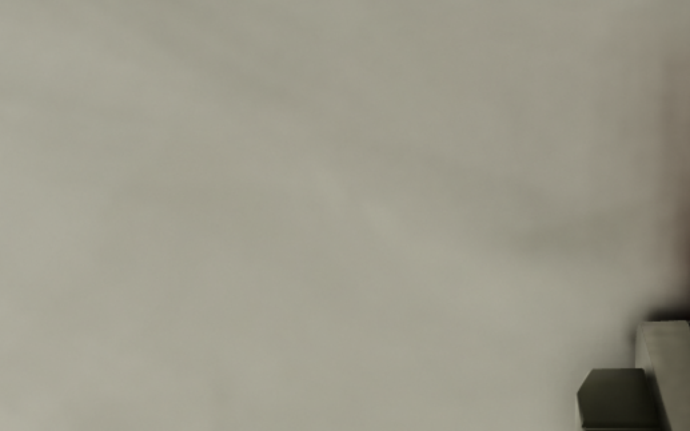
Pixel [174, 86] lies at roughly 146mm from the camera.
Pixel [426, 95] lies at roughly 146mm from the camera.
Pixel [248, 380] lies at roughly 170mm from the camera.
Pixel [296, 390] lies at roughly 171mm from the camera.
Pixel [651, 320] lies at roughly 163mm from the camera.
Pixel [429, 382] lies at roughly 170mm from the camera.
